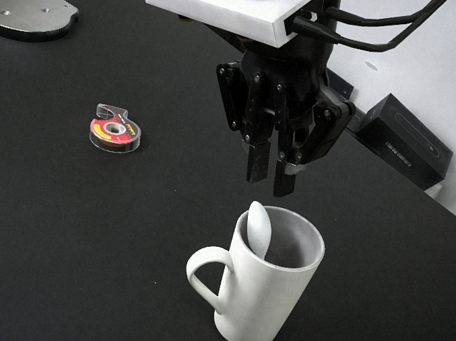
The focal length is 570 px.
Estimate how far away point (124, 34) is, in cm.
103.8
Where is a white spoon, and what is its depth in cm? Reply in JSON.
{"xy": [261, 234], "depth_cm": 54.1}
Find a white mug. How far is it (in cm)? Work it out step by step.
Location: (240, 298)
Endpoints: (214, 312), (316, 229)
Size in the image = sqrt((316 - 214)^2 + (312 - 229)^2) = 132 px
Actual size ≈ 13.1 cm
Depth = focal length * actual size / size in the image = 570 * 13.1 / 132 = 56.6 cm
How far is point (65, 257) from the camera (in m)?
0.60
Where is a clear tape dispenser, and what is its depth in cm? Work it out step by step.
Location: (114, 129)
Endpoints: (90, 123), (140, 136)
Size in the image = sqrt((140 - 90)^2 + (136 - 123)^2) = 52 px
Actual size ≈ 6.9 cm
Depth = focal length * actual size / size in the image = 570 * 6.9 / 52 = 75.6 cm
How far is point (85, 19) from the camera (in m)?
1.04
